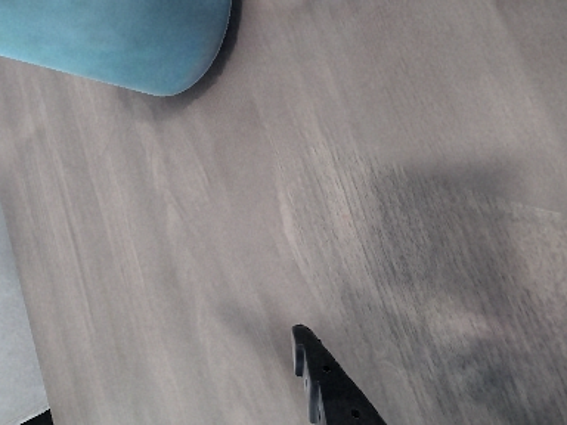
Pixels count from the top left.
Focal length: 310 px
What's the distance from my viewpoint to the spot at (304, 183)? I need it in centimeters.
15.1 cm
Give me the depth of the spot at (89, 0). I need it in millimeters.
106 mm
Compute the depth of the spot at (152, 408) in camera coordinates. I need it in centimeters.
23.6 cm
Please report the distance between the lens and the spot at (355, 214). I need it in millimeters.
139 mm
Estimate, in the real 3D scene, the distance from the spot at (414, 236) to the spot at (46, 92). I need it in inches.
13.6 in
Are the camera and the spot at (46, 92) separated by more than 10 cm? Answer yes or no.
yes
